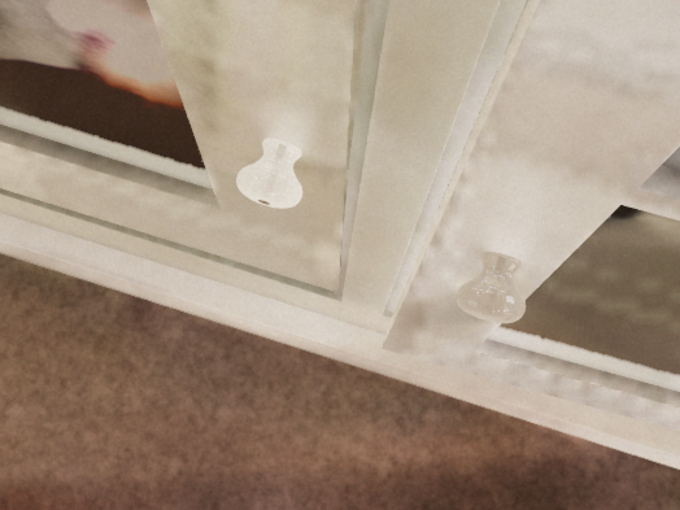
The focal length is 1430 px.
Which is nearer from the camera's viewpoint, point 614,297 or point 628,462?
point 614,297

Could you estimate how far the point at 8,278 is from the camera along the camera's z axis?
1244mm

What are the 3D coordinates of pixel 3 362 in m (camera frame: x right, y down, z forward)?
(-0.289, 0.092, 1.230)

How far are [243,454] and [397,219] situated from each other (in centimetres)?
49.8

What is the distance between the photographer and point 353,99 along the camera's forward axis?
0.60 metres

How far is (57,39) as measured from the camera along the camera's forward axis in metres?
0.68

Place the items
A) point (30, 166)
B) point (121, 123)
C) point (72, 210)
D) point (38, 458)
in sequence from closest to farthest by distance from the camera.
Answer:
point (121, 123), point (30, 166), point (72, 210), point (38, 458)

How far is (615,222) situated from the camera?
602 millimetres

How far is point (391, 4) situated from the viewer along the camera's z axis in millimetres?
467

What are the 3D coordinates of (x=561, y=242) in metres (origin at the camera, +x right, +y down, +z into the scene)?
(0.095, -0.006, 0.614)

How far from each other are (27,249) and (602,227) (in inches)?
28.36

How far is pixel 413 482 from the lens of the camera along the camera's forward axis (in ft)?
3.99

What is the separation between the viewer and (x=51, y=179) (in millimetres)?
1007

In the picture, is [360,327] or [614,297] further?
[360,327]

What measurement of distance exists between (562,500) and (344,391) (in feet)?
0.68

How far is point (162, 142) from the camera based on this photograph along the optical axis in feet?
2.72

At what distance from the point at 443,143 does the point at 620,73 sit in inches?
8.03

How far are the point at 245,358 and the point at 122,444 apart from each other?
0.13m

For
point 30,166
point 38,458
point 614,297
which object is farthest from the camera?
point 38,458

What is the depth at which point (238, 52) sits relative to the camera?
57.0cm

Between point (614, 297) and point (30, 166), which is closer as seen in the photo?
point (614, 297)

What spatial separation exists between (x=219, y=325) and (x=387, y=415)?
0.17m

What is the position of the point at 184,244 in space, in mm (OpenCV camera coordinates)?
(-120, -8, 1111)
